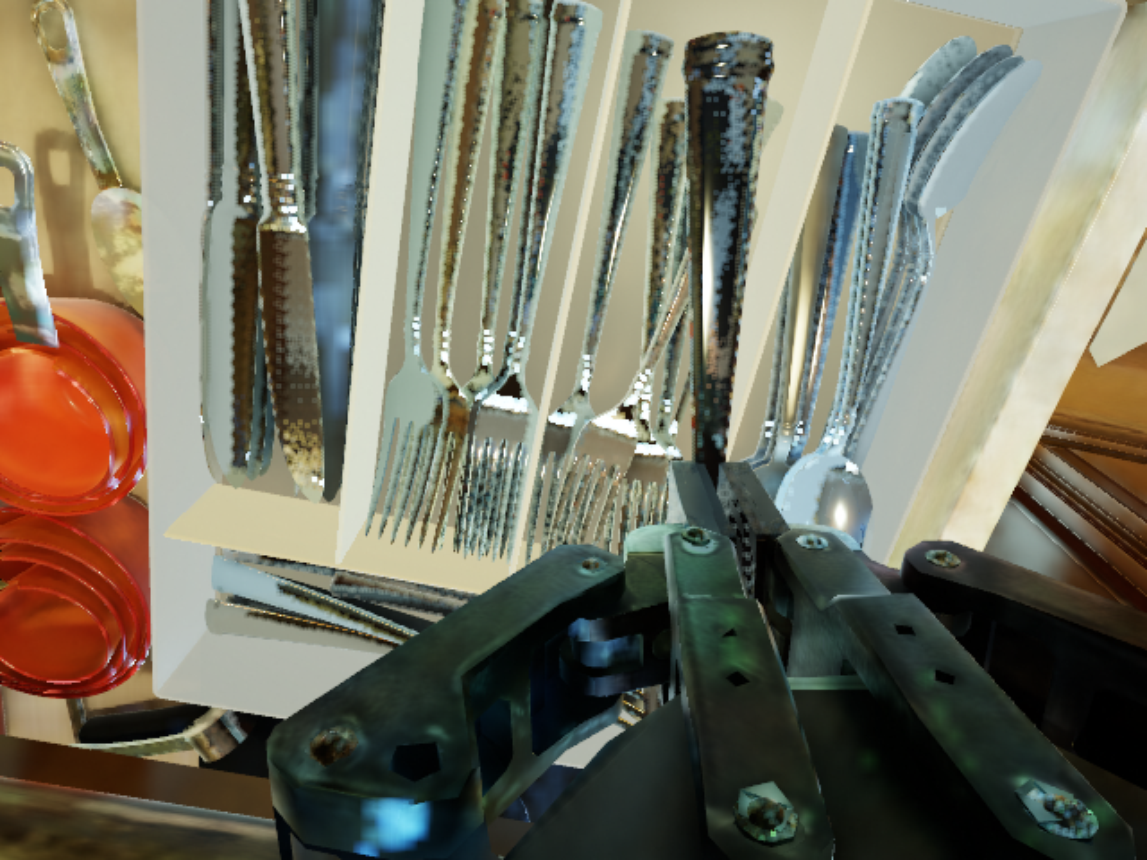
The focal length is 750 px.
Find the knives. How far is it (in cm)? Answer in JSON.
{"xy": [301, 432], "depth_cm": 30.7}
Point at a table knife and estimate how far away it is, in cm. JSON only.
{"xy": [337, 18], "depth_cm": 24.6}
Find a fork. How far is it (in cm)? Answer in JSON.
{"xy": [667, 389], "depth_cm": 30.3}
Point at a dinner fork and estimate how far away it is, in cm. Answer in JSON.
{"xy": [474, 65], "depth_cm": 26.5}
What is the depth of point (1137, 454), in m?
0.96
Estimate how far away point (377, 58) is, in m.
0.26
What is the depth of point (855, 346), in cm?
27.6
